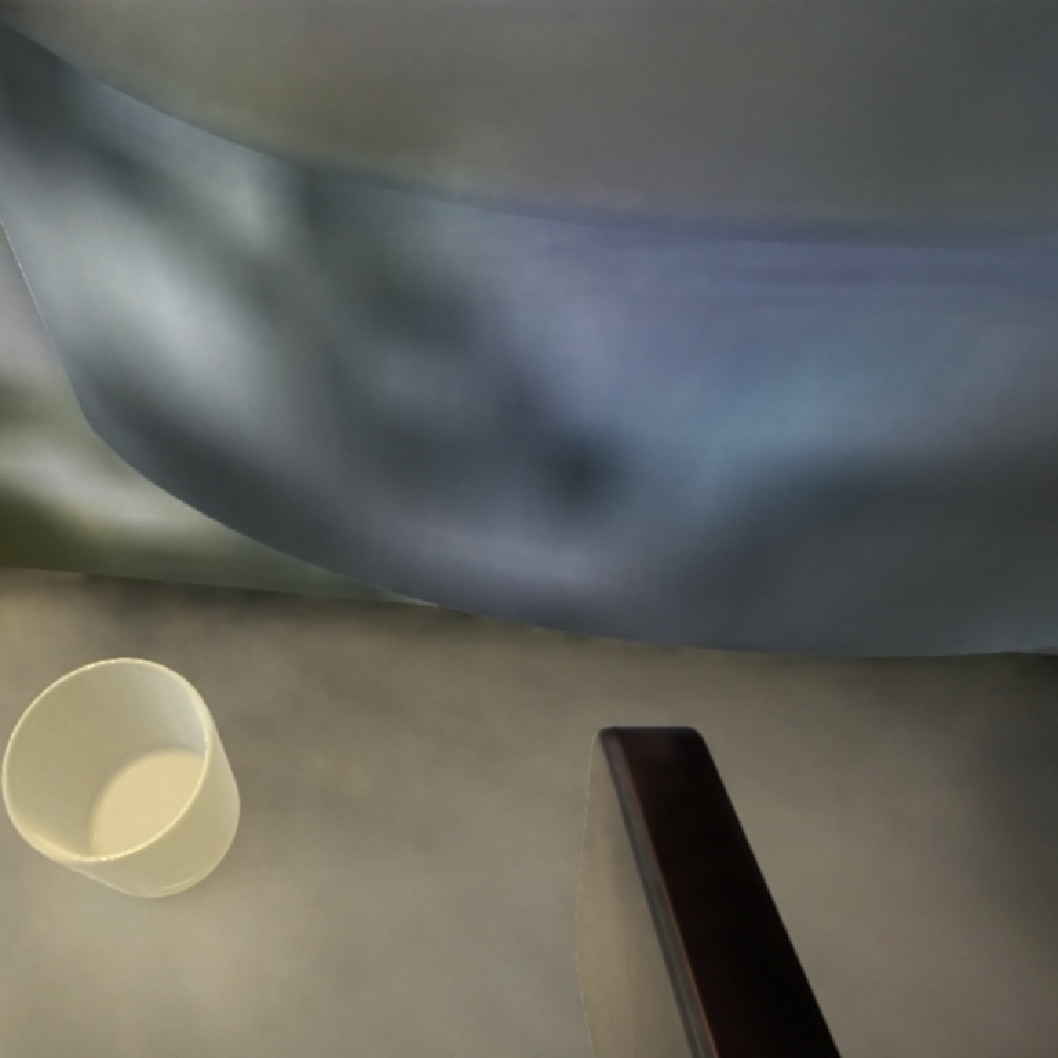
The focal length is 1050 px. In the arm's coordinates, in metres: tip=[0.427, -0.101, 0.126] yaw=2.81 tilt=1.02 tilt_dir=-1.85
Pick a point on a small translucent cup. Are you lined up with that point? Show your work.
Small translucent cup: pixel (120, 759)
Where the gripper would land if it went straight down: (376, 1035)
Gap right in the image ≈ -0.055 m
Gap up in the image ≈ 0.054 m
Image right, in the arm's axes = (cos(yaw), sin(yaw)) = (cos(2.81), sin(2.81)) = (-0.946, 0.326)
Image up, in the arm's axes = (-sin(yaw), cos(yaw)) = (-0.326, -0.946)
Move = gap right × image right + gap up × image up = -0.055 × (-0.946, 0.326) + 0.054 × (-0.326, -0.946) = (0.034, -0.069) m
Target = tip + move = (0.427, -0.101) + (0.034, -0.069) = (0.461, -0.170) m
Length of the move = √(0.034² + (-0.069)²) = 0.077 m
Lined up (within 0.02 m)? 0.077 ≥ 0.02, so no
